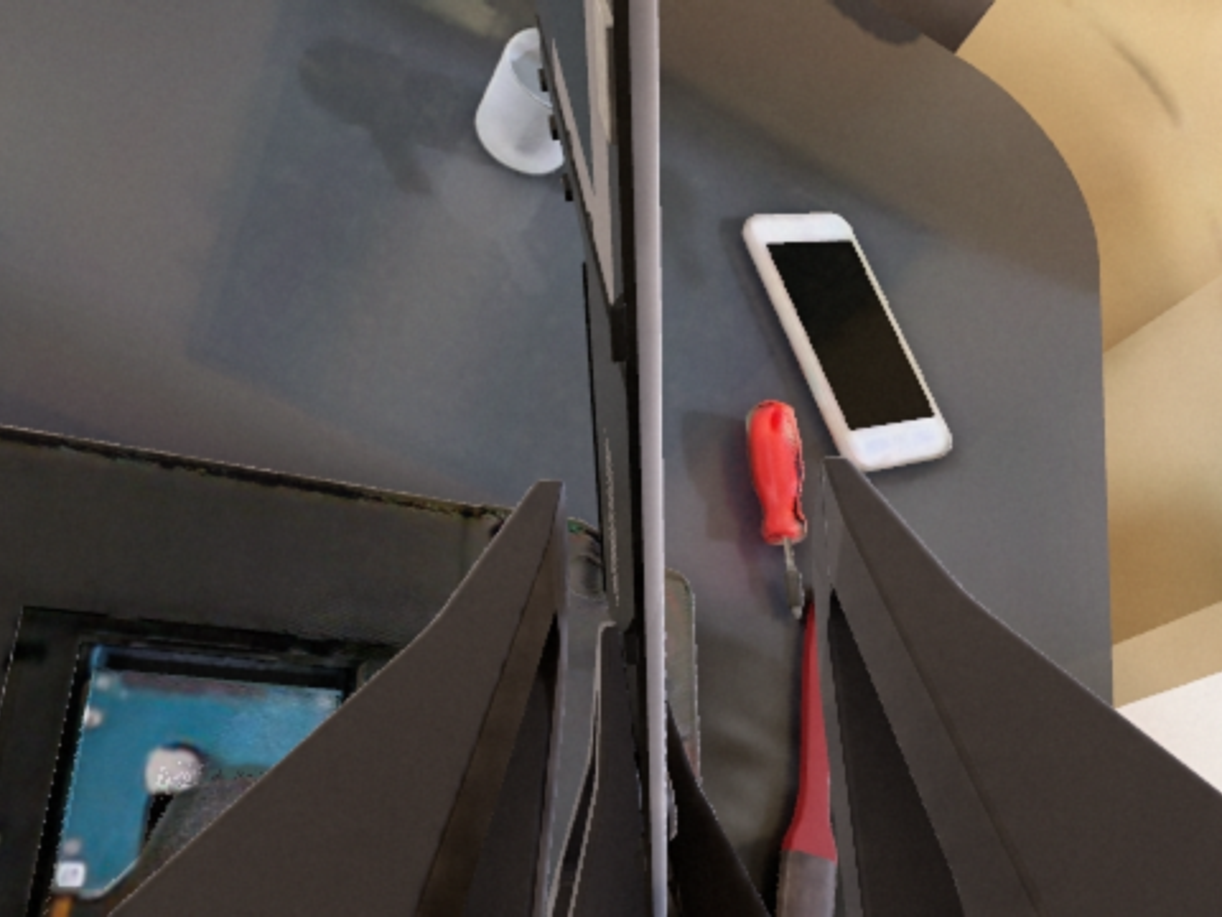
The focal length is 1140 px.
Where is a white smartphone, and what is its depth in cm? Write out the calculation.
Position in the image: (831, 304)
Endpoints: (787, 214), (903, 463)
Apparent size = sqrt((903 - 787)^2 + (463 - 214)^2) = 275 px
True size: about 14.5 cm
Distance = focal length * true size / apparent size = 1140 * 14.5 / 275 = 60.1 cm
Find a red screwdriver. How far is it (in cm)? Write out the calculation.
Position in the image: (775, 464)
Endpoints: (768, 400), (789, 608)
Apparent size = sqrt((789 - 768)^2 + (608 - 400)^2) = 209 px
True size: about 9.4 cm
Distance = focal length * true size / apparent size = 1140 * 9.4 / 209 = 51.3 cm
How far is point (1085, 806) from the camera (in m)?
0.069
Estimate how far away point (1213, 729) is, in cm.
176.7
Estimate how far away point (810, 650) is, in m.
0.480
